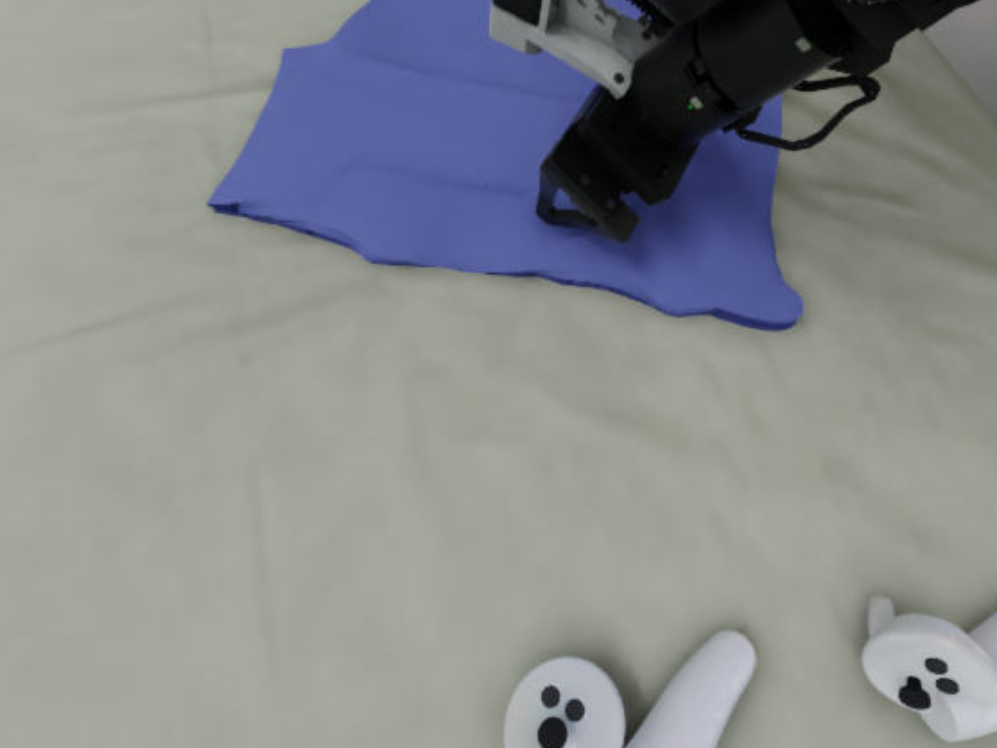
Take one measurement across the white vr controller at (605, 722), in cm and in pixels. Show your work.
Real size ≈ 10.7 cm
Edges: (504, 739), (736, 701)
Size in pixels = √((736 - 504)² + (739 - 701)²) = 235 px
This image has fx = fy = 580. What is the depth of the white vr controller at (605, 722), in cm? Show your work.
Distance from the camera = focal length · real size / size in pixels = 580 · 10.7 / 235 = 26.4 cm
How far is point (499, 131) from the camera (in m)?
0.440
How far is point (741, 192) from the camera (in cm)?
42.0
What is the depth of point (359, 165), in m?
0.427
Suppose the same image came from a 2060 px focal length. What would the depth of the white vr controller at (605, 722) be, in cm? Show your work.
Distance from the camera = focal length · real size / size in pixels = 2060 · 10.7 / 235 = 93.8 cm
